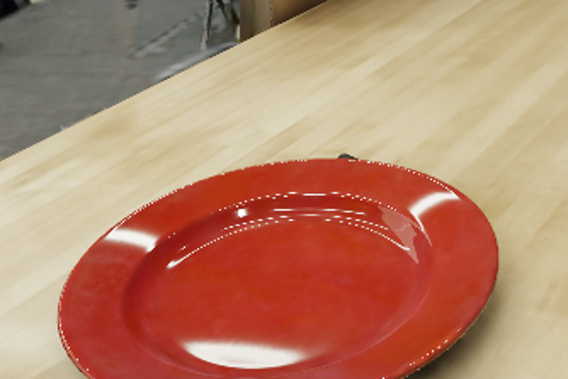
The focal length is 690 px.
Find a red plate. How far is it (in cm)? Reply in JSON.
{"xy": [204, 313], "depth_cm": 41.2}
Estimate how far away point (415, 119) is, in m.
0.608
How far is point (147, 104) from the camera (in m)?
0.743
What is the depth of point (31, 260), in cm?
50.2
